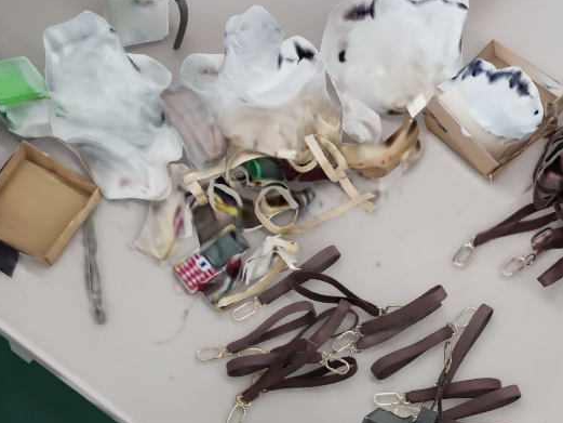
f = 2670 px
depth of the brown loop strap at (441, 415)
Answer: About 425 centimeters.
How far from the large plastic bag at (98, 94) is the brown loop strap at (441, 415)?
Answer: About 76 centimeters.
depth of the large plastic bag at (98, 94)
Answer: About 436 centimeters.
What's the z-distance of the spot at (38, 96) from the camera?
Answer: About 442 centimeters.
